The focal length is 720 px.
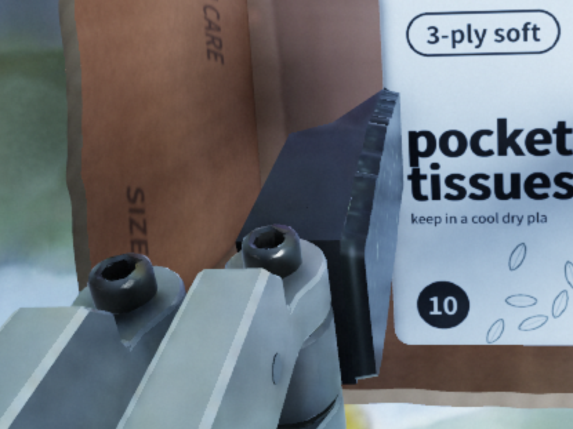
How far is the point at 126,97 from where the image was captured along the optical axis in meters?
0.15

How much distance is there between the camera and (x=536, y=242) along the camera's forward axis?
11.5 cm

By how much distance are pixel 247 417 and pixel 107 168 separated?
0.337ft

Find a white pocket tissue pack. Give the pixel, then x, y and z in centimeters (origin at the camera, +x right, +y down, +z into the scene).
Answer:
(510, 192), at (3.6, -0.3, 11.3)

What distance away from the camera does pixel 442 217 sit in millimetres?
117

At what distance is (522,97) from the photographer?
0.11m

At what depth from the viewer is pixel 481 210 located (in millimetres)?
115

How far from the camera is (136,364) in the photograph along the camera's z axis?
6.7cm

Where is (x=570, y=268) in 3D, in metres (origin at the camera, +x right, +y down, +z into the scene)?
(0.047, 0.009, 0.114)

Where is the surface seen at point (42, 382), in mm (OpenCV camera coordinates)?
(-15, 11, 54)

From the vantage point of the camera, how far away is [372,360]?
8.4 cm

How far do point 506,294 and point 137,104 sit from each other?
3.41 inches

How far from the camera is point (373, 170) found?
8.8 centimetres
